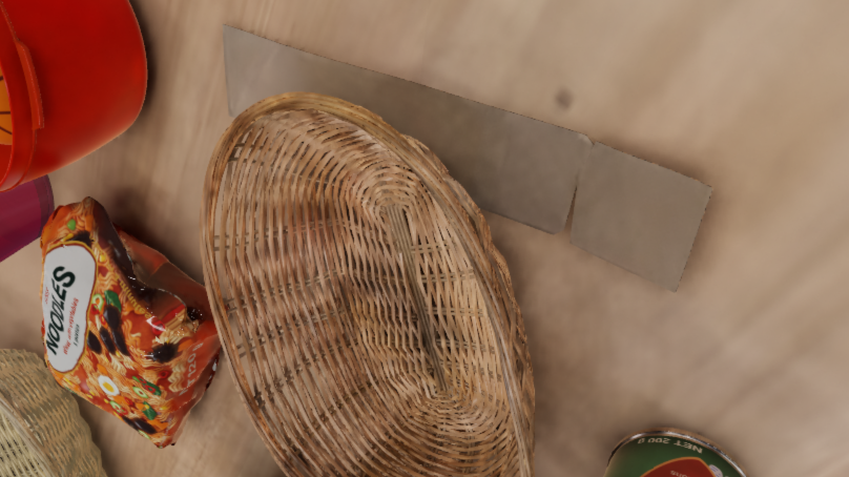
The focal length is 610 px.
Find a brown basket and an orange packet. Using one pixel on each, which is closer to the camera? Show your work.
Brown basket: pixel (515, 367), depth ~ 22.3 cm
Orange packet: pixel (132, 331), depth ~ 35.0 cm
Comparison: 22.3 < 35.0
Answer: brown basket
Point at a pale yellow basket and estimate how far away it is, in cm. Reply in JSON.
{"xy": [68, 442], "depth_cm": 50.8}
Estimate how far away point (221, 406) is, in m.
0.43
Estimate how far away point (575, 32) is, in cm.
22.4
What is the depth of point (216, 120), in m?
0.32
